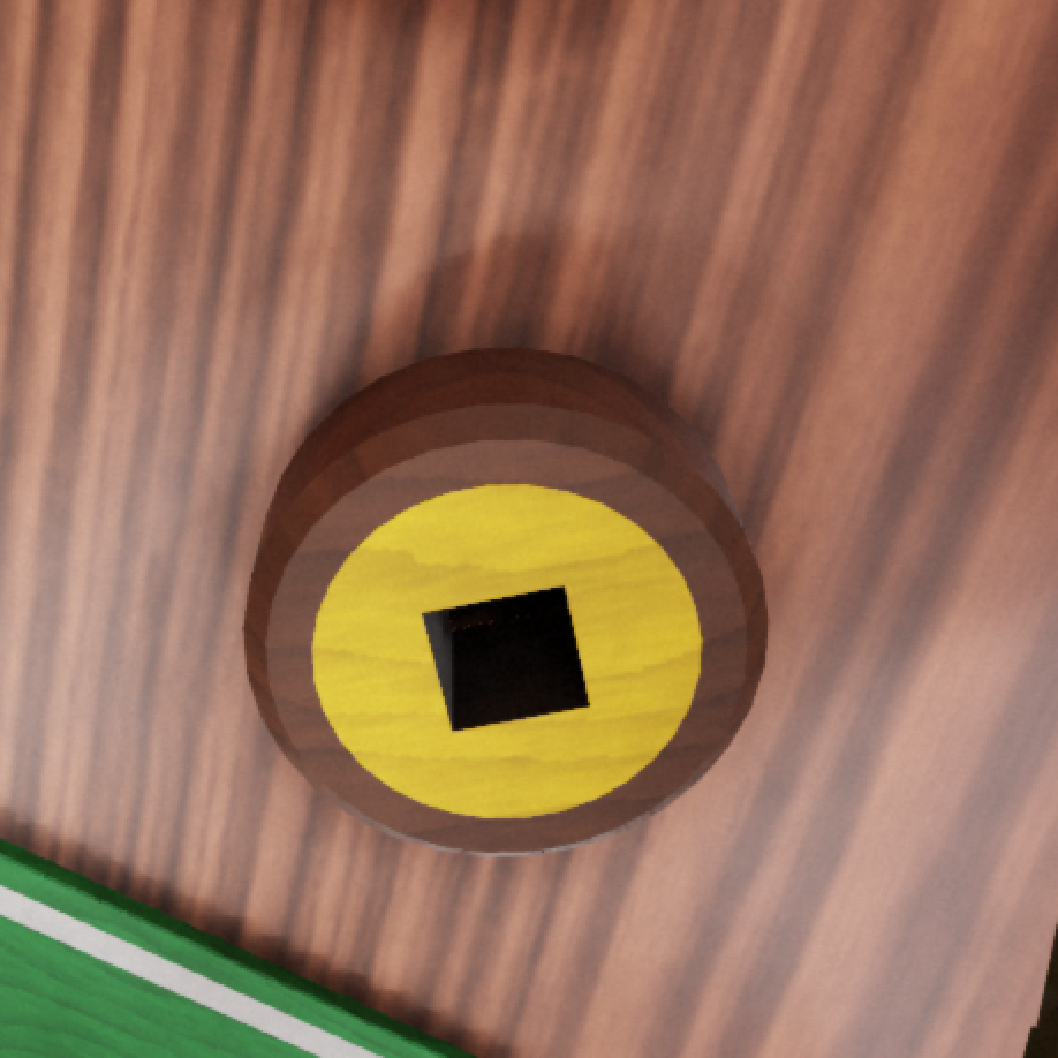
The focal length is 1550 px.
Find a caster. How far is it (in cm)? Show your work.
Pixel: (584, 469)
Endpoints: (253, 696), (739, 514)
Span in pixels = sqrt((739 - 253)**2 + (696 - 514)**2) = 519 px
Real span ~ 5.1 cm
Depth = focal length * real span / span in pixels = 1550 * 5.1 / 519 = 15.2 cm
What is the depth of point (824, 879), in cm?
19.0
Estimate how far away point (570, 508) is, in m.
0.144
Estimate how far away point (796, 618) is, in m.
0.174
